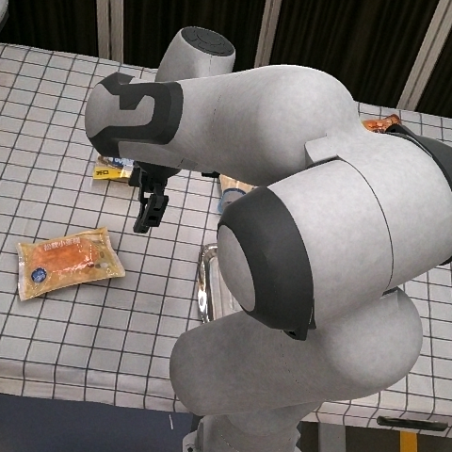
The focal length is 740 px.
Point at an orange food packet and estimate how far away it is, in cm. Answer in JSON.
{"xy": [94, 252], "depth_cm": 124.6}
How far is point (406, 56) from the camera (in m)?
1.947
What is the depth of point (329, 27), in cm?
207.7
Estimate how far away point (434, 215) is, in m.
0.545
